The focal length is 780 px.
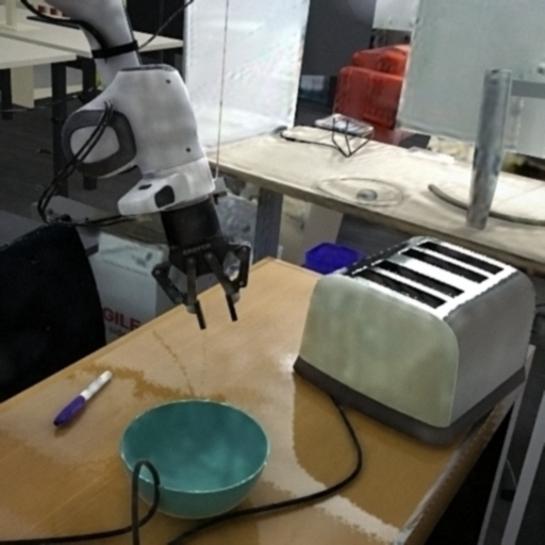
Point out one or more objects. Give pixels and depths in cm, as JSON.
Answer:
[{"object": "teal bowl", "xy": [199, 460], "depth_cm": 95.7}]

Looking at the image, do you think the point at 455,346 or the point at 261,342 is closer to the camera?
the point at 455,346

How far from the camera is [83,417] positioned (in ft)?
3.363

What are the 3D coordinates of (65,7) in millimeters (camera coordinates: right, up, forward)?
(-265, 338, 993)

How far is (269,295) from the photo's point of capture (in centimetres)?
140.9

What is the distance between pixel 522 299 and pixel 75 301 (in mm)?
725

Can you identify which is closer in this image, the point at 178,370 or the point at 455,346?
the point at 455,346

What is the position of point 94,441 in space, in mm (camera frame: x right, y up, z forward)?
(-226, -214, 983)

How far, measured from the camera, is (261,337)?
1264 millimetres

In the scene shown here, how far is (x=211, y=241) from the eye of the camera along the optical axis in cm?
104.1

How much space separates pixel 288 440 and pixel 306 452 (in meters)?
0.032

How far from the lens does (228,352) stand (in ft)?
3.974

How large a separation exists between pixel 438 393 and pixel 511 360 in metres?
0.195

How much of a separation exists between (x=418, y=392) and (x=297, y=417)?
0.558ft

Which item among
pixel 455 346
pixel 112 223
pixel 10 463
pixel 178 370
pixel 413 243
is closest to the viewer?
pixel 10 463

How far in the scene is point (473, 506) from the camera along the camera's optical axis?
141.0 cm

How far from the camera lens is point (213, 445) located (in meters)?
0.967

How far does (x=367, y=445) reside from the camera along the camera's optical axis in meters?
1.028
